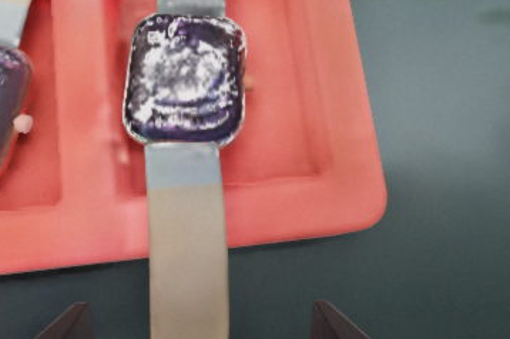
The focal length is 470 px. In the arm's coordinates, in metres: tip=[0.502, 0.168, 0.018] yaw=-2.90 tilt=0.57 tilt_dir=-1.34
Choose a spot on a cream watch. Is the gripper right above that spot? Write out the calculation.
Cream watch: at (207, 84)
Spot straight below the gripper: (201, 309)
Gap right in the picture ≈ 0.003 m
Gap up in the picture ≈ 0.061 m
Picture right, in the arm's axes = (cos(yaw), sin(yaw)) = (cos(-2.90), sin(-2.90)) = (-0.971, -0.239)
Picture up, in the arm's axes = (-sin(yaw), cos(yaw)) = (0.239, -0.971)
Move = gap right × picture right + gap up × picture up = 0.003 × (-0.971, -0.239) + 0.061 × (0.239, -0.971) = (0.012, -0.060) m
Target = tip + move = (0.502, 0.168) + (0.012, -0.060) = (0.514, 0.108) m
Length of the move = √(0.012² + (-0.060)²) = 0.061 m
Lined up (within 0.02 m)? 0.061 ≥ 0.02, so no
